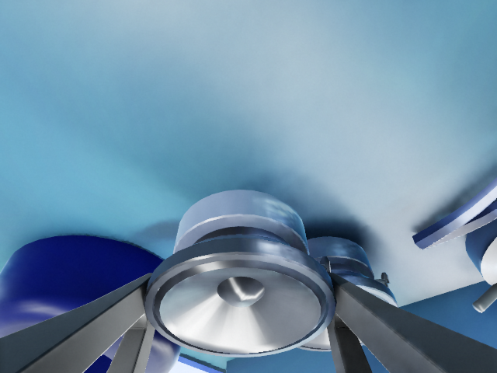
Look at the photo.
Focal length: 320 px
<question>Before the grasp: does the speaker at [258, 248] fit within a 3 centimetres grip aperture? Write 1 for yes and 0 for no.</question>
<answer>0</answer>
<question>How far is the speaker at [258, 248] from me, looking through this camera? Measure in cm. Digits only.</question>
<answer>8.3</answer>
